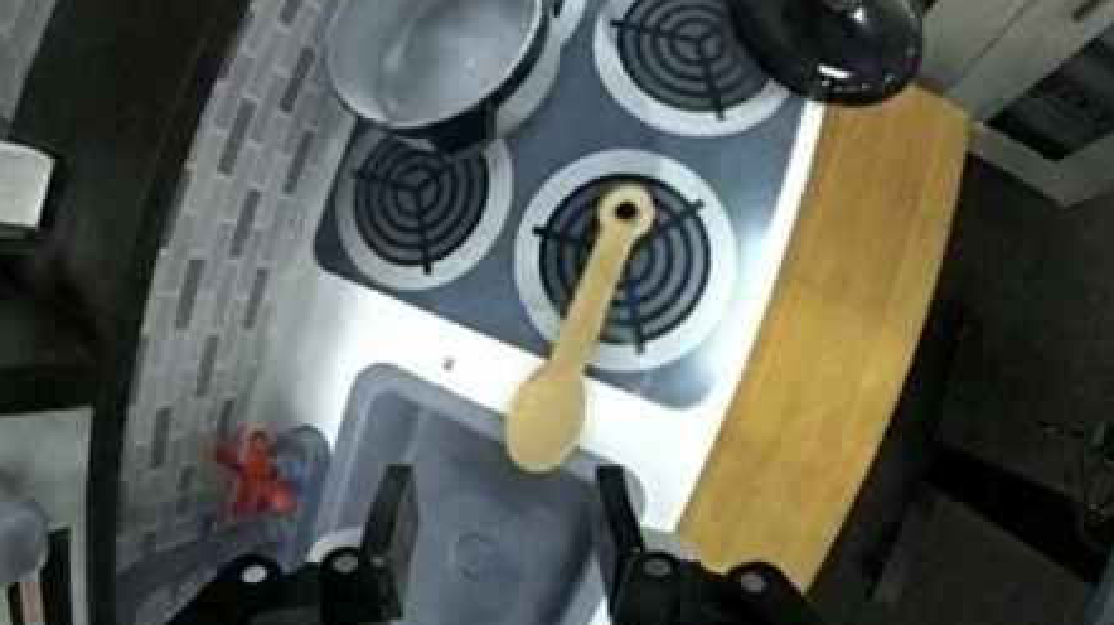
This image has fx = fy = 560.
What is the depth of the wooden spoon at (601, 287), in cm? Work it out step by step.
Physical size ≈ 15.8 cm
Endpoints: (524, 468), (644, 189)
Size in the image = √((644 - 524)² + (468 - 189)²) = 304 px
Distance from the camera = focal length × physical size / size in the image = 560 × 15.8 / 304 = 29.1 cm
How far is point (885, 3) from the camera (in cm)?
21.6
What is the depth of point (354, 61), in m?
0.29
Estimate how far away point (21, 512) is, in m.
0.08
